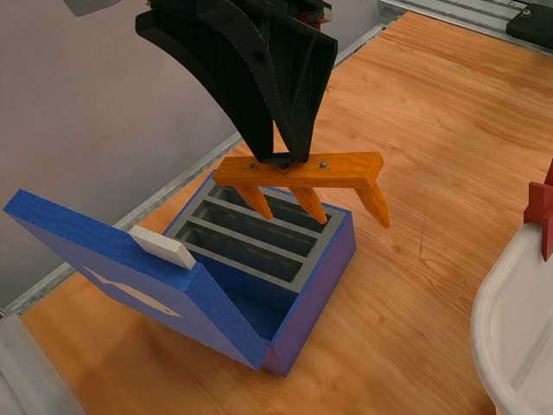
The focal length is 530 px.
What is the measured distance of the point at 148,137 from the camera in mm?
682

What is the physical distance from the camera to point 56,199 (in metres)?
0.632

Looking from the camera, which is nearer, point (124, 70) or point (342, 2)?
point (124, 70)

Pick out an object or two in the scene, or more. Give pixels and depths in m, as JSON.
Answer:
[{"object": "bar", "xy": [295, 175], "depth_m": 0.349}, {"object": "tackle box", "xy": [216, 290], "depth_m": 0.338}]

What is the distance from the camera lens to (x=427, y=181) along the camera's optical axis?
0.612 m

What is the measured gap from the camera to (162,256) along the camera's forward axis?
0.318 m

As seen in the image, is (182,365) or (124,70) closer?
(182,365)

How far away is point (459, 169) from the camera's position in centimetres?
61.5

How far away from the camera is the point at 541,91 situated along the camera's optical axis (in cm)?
67.1

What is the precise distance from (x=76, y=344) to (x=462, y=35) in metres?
0.656

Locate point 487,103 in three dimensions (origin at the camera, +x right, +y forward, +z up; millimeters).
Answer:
(267, 675, 131)

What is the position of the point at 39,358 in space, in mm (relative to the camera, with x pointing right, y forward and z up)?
(-247, 557, -157)

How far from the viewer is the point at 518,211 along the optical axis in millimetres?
563

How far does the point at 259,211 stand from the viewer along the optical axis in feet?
1.382

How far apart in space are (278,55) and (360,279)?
0.290 metres

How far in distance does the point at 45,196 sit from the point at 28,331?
152 mm

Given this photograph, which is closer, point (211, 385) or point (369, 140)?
point (211, 385)

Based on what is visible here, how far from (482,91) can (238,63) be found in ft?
1.482
